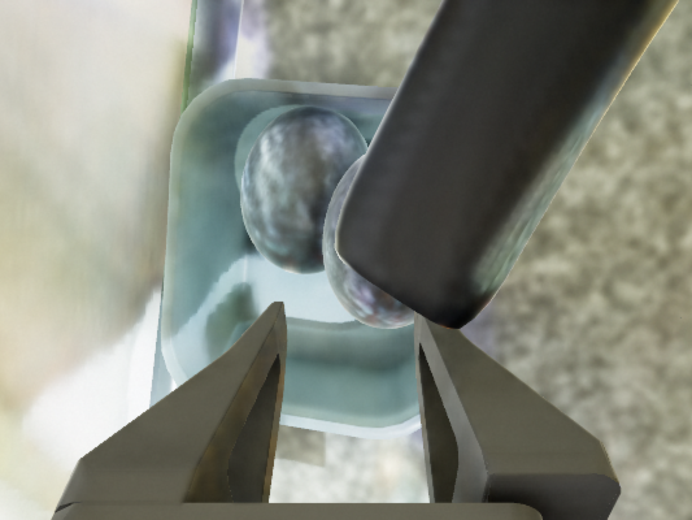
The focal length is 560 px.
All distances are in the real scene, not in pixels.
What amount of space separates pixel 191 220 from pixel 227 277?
0.106 ft

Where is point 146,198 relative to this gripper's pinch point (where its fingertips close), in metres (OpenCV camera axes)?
(-0.072, -0.037, 0.043)

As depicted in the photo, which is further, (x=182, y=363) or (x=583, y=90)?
(x=182, y=363)

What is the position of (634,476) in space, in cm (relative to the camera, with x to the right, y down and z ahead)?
(10.9, 8.2, 20.9)

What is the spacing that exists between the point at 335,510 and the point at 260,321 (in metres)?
0.07

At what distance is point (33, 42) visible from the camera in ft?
0.46

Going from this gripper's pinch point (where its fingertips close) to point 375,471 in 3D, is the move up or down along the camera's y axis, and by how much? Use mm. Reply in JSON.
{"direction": "down", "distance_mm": 72}

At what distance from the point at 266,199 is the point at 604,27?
0.12 meters

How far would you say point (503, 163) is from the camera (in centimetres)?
8.3

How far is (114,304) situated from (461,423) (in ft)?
0.46

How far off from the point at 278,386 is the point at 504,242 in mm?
82

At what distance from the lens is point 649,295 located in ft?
0.66

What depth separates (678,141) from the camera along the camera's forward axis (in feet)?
0.63

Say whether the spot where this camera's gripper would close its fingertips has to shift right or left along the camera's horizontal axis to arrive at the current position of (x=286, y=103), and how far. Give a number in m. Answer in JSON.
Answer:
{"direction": "left", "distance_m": 0.021}

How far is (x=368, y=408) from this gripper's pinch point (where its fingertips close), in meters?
0.05

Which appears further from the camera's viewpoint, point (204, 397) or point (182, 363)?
point (182, 363)

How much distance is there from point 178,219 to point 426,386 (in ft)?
0.34

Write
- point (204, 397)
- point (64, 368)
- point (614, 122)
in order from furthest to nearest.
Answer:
point (614, 122) → point (64, 368) → point (204, 397)

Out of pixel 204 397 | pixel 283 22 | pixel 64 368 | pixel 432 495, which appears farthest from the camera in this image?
pixel 283 22

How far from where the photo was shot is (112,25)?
166 millimetres

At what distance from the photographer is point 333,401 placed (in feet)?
0.65

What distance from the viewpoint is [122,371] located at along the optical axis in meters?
0.21

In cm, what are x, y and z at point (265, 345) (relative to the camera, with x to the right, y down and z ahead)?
(-1.8, 2.0, 12.9)

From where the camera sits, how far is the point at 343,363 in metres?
0.22

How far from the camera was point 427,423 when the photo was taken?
137 mm

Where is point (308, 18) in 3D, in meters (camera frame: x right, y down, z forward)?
(-0.014, -0.092, 0.214)

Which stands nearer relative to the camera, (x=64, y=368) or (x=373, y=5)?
(x=64, y=368)
